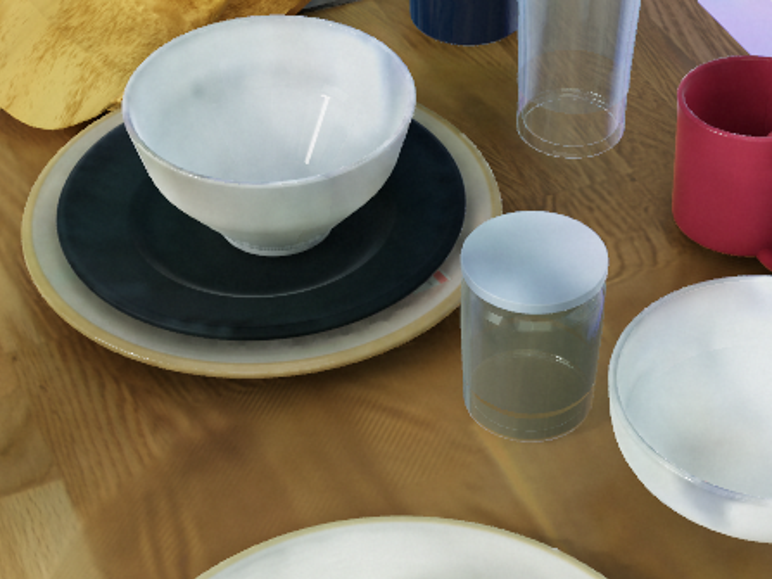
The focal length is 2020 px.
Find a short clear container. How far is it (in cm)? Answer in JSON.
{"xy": [503, 388], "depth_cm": 97.2}
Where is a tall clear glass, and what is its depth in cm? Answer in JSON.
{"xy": [575, 95], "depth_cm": 113.5}
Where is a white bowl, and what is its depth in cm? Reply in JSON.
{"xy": [266, 111], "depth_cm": 112.5}
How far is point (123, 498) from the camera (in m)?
0.971
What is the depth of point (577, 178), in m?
1.154
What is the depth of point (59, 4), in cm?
121.2
